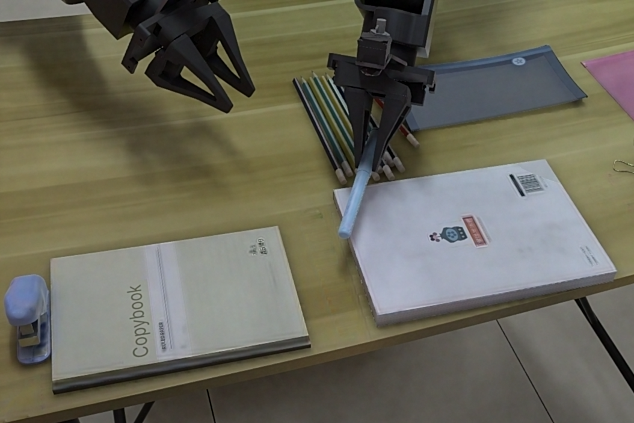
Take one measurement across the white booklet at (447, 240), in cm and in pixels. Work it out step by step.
True size ≈ 24.0 cm
Opposite edges: (353, 259), (581, 215)
Apparent size = √((581 - 353)² + (259 - 215)²) = 232 px
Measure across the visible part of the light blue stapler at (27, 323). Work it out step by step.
True size ≈ 7.5 cm
Opposite edges: (26, 275), (28, 365)
Apparent size = √((28 - 26)² + (365 - 275)²) = 90 px
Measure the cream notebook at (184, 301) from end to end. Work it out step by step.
True size ≈ 21.1 cm
Opposite edges: (51, 326), (294, 282)
Apparent size = √((294 - 51)² + (326 - 282)²) = 247 px
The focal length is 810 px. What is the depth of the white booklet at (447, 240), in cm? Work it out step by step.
Depth = focal length × true size / apparent size = 810 × 24.0 / 232 = 83.8 cm
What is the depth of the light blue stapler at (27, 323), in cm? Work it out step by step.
Depth = focal length × true size / apparent size = 810 × 7.5 / 90 = 67.5 cm
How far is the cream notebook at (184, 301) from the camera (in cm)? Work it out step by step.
Depth = focal length × true size / apparent size = 810 × 21.1 / 247 = 69.2 cm
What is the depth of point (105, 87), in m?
0.939
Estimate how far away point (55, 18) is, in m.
1.029
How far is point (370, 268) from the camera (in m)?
0.753
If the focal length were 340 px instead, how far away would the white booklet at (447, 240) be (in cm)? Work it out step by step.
Depth = focal length × true size / apparent size = 340 × 24.0 / 232 = 35.2 cm
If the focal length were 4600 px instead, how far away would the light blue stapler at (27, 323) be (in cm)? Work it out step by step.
Depth = focal length × true size / apparent size = 4600 × 7.5 / 90 = 383.3 cm
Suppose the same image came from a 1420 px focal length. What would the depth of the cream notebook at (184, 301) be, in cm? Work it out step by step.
Depth = focal length × true size / apparent size = 1420 × 21.1 / 247 = 121.3 cm
